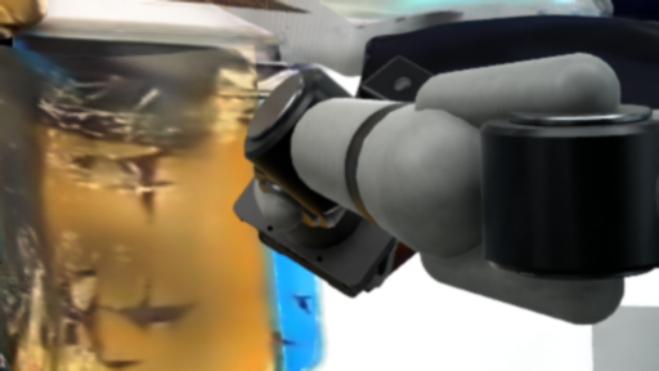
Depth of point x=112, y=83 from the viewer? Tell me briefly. Depth: 1.8 m.
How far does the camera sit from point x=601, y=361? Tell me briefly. Around 1.6 m.
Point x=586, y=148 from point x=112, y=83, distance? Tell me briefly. It's about 0.9 m.
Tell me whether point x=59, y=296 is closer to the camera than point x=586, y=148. No
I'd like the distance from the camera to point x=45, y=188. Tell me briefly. The camera is 1.7 m from point x=45, y=188.
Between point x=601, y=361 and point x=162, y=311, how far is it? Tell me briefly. ~0.3 m
